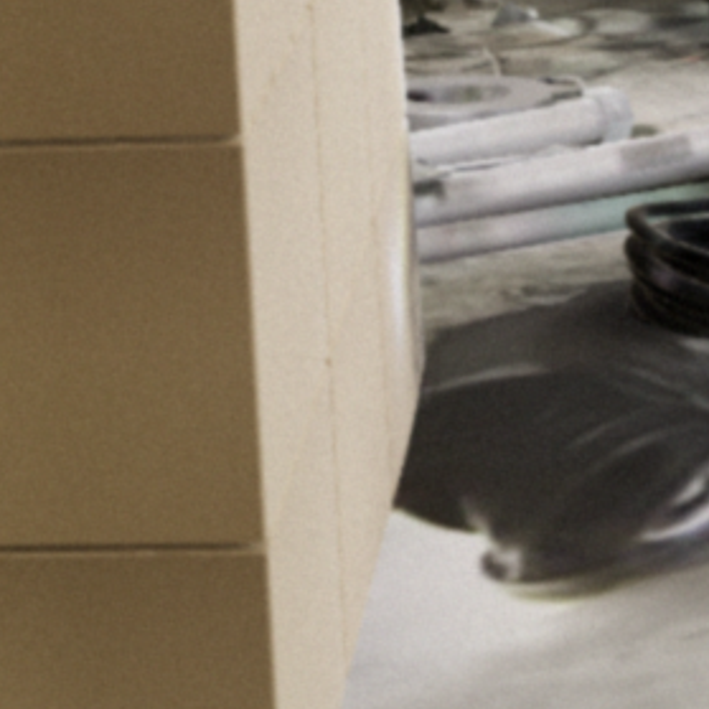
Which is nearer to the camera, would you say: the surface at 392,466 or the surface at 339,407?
surface at 339,407
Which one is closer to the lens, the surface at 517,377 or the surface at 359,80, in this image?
surface at 359,80
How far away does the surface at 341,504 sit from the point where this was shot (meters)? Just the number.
2.95
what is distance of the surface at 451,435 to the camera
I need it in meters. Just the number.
3.56
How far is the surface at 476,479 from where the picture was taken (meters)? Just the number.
3.44
